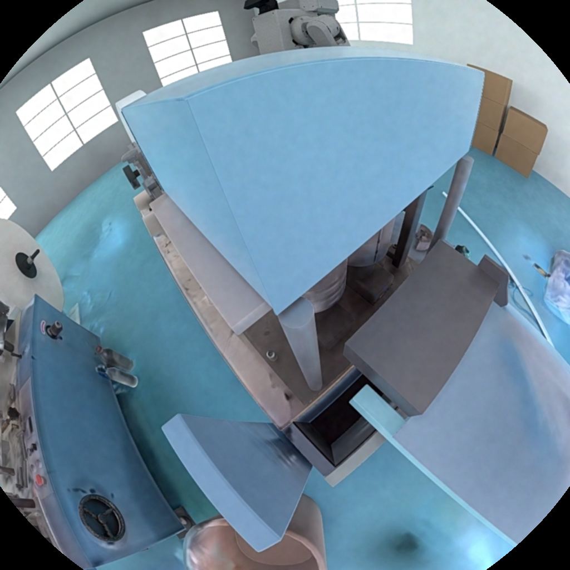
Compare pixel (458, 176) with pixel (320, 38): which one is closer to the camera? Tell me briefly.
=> I'd say pixel (458, 176).
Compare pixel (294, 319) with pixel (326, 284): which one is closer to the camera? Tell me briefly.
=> I'd say pixel (294, 319).
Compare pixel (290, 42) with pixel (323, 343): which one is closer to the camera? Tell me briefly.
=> I'd say pixel (323, 343).
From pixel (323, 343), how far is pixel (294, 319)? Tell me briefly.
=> Close to 0.297 metres.
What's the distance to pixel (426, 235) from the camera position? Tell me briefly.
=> Around 0.574 metres.
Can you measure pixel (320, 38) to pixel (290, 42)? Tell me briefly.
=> Straight line: 0.141 metres.
